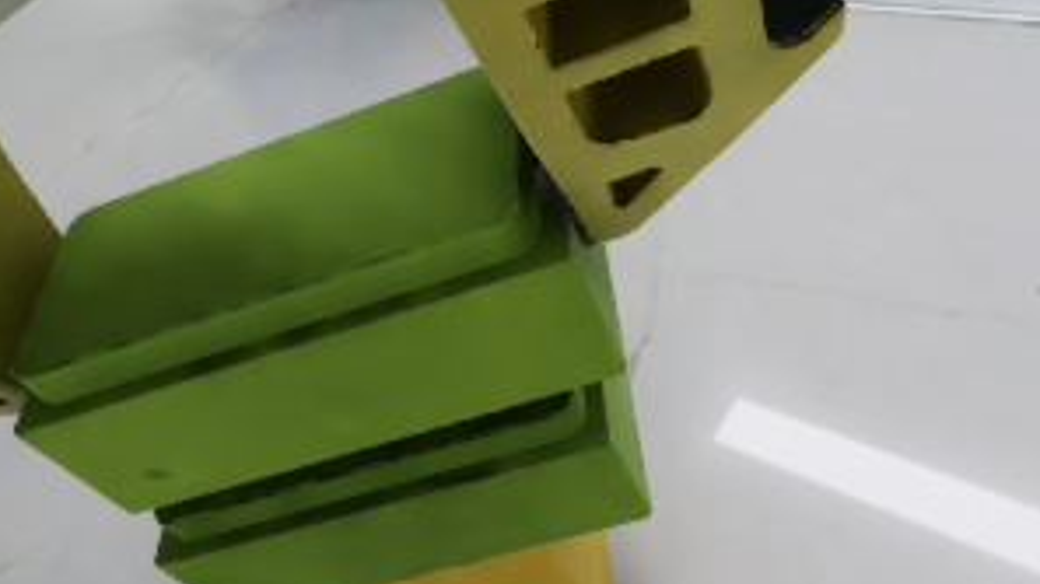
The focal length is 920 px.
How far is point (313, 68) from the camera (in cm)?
32.1
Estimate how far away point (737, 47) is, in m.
0.069
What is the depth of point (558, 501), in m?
0.116
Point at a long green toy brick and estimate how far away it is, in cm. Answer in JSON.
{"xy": [425, 326], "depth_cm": 9.0}
